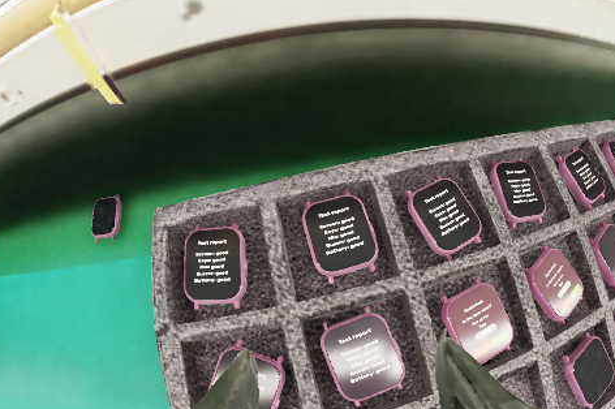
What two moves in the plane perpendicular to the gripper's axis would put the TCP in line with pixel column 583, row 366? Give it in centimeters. right by 15.6, then down by 7.0
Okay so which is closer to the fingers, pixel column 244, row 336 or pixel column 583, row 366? pixel column 244, row 336
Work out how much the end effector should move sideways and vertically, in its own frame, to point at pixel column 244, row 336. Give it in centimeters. left by 5.7, then down by 5.4
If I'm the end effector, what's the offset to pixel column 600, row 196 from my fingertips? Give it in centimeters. right by 21.1, then up by 0.8, then forward by 11.0
